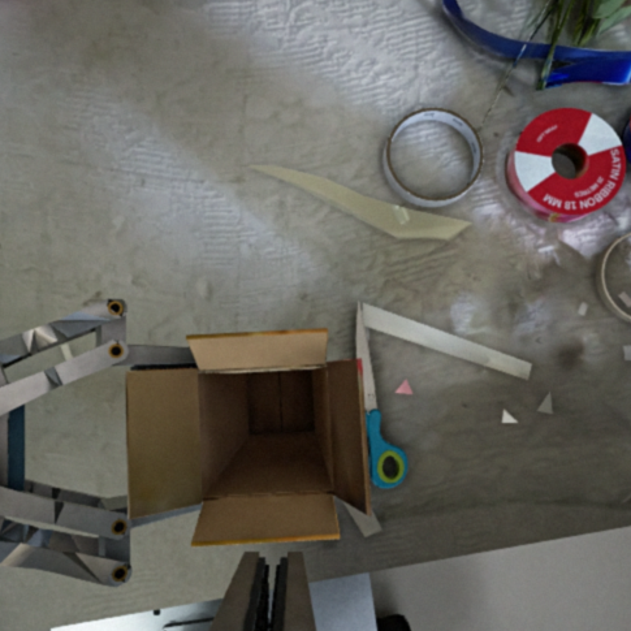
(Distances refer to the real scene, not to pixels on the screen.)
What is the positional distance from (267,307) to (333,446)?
0.690 feet

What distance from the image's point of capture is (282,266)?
37.7 cm

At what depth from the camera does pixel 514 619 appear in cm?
104.4

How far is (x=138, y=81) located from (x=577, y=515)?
0.522 m

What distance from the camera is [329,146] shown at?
15.46 inches

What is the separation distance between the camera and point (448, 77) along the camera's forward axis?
406mm

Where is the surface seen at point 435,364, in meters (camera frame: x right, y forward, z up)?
(0.099, 0.372, -0.042)

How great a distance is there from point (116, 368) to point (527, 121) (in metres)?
0.413

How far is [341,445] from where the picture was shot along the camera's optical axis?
0.169 meters

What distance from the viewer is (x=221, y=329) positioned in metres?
0.368

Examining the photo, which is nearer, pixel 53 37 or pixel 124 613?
pixel 124 613

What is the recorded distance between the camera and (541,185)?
37.6 centimetres

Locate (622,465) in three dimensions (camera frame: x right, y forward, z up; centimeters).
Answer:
(25.1, 36.8, -12.4)

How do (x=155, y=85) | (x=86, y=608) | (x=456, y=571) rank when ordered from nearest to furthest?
(x=86, y=608) → (x=155, y=85) → (x=456, y=571)

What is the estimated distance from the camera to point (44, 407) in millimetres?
353

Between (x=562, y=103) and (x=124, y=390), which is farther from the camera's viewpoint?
(x=562, y=103)

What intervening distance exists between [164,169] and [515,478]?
1.287 ft
